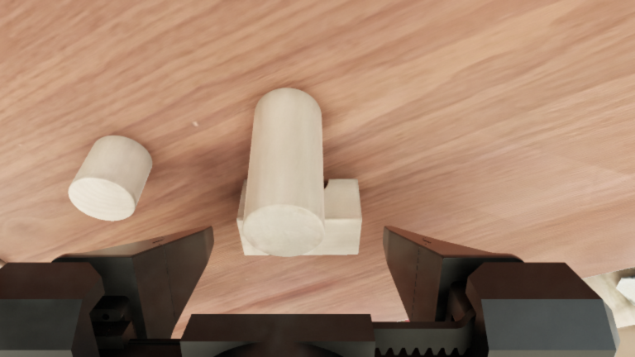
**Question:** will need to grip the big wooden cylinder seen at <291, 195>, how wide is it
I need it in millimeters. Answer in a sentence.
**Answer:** In reality, the big wooden cylinder seen at <291, 195> is 30 millimetres wide.

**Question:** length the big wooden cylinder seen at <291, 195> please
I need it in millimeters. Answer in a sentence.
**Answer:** The longest side of the big wooden cylinder seen at <291, 195> is approximately 72 millimetres.

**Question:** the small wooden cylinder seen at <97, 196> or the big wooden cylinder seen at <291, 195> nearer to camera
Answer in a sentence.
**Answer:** Depth-wise, of the small wooden cylinder seen at <97, 196> and the big wooden cylinder seen at <291, 195>, the nearer is the big wooden cylinder.

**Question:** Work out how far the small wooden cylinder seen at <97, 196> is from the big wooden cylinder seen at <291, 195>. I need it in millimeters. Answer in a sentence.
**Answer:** Between the small wooden cylinder seen at <97, 196> and the big wooden cylinder seen at <291, 195>, the distance is 97 millimetres.

